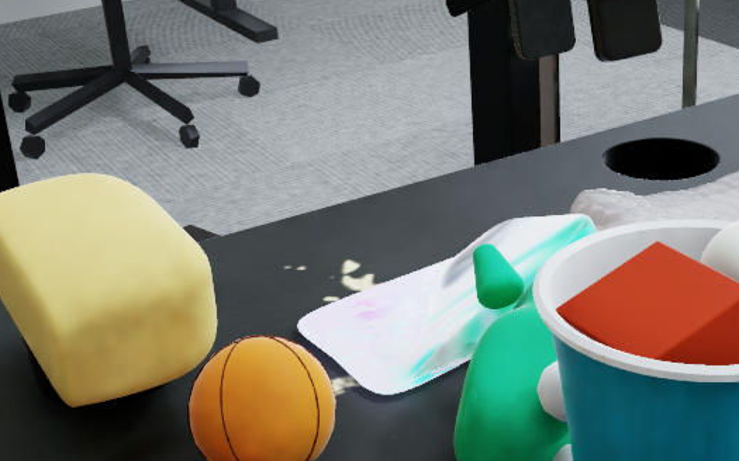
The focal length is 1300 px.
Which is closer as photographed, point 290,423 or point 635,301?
point 635,301

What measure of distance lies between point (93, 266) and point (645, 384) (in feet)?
0.85

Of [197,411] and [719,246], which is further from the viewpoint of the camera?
[197,411]

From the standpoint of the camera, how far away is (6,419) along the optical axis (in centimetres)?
59.1

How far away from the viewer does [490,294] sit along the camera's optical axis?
56.3 cm

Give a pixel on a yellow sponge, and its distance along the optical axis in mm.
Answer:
[154, 323], 532 mm

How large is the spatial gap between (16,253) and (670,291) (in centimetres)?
29.8

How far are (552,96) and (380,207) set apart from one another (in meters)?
0.23

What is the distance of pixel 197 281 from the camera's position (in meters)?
0.55

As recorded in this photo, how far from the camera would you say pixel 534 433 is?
19.30 inches

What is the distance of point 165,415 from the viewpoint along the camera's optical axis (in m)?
0.58

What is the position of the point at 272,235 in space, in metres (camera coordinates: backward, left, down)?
(-0.753, 0.056, 0.003)

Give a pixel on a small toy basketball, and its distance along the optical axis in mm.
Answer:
[273, 433], 499 mm

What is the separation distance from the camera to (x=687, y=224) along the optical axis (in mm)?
443

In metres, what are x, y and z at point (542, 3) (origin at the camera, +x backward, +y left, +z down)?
(-0.446, -0.060, -0.078)

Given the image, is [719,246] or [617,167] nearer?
[719,246]

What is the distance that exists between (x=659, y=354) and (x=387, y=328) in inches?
10.84

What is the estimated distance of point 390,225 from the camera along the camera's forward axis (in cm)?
75.4

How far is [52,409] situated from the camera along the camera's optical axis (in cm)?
59.6
